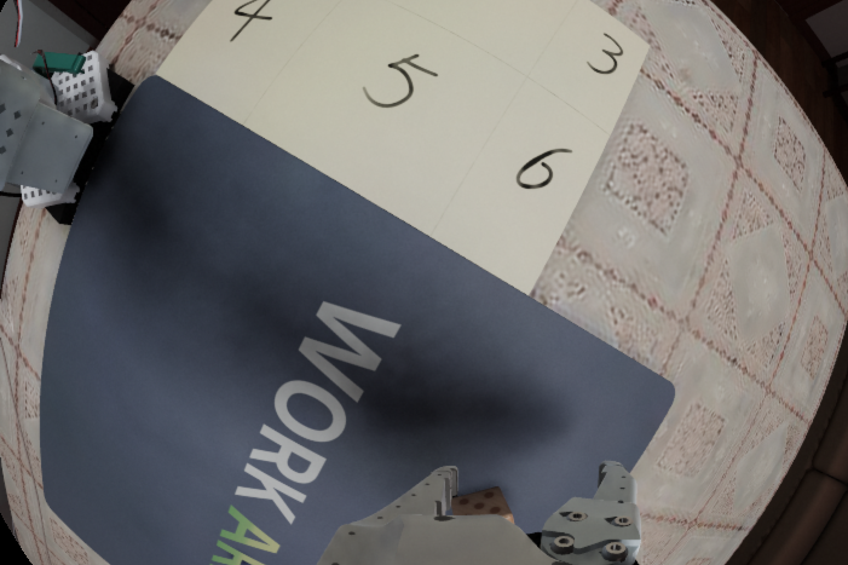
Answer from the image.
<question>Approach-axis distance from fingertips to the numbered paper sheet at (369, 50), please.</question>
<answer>roughly 0.9 cm</answer>
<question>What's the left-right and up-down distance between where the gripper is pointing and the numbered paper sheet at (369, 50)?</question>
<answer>left by 6.1 cm, up by 20.1 cm</answer>
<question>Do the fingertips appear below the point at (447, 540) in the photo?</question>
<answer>no</answer>
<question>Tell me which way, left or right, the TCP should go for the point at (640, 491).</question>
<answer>right</answer>
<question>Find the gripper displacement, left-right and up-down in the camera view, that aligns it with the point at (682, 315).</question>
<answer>right by 12.9 cm, up by 6.0 cm</answer>
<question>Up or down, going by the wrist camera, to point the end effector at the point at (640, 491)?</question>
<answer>down</answer>
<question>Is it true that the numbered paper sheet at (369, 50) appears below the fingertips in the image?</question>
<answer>no</answer>
